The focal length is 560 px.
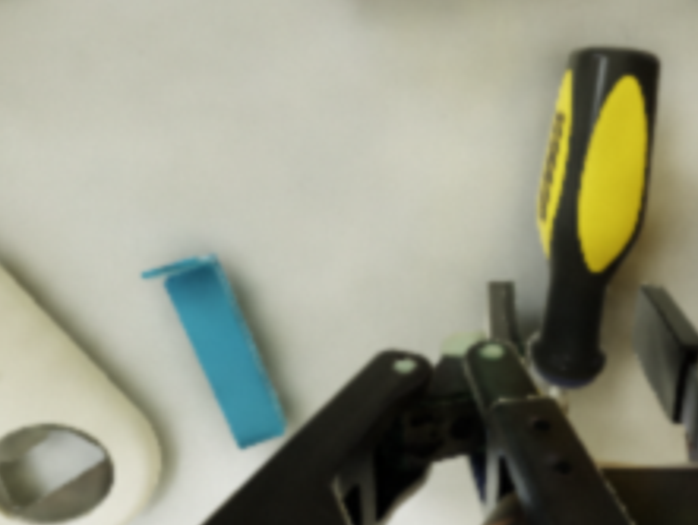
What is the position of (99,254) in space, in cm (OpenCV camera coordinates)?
(-6.0, -0.4, 16.7)

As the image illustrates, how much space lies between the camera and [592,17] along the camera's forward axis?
141 millimetres

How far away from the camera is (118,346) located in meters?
0.17

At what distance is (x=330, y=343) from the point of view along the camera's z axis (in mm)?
174

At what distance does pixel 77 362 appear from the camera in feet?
0.55

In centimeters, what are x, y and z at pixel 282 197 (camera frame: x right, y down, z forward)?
(-1.4, -1.9, 16.1)

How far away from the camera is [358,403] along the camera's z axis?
10.5 centimetres

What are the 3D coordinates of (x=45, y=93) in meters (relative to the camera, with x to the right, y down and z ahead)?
(-0.069, -0.043, 0.155)

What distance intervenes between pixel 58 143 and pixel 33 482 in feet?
0.32

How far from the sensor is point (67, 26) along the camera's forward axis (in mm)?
150

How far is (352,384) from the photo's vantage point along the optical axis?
4.36 inches

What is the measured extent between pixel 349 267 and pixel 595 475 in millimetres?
100

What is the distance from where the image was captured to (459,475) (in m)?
0.19

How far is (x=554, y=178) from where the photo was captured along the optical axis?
135mm
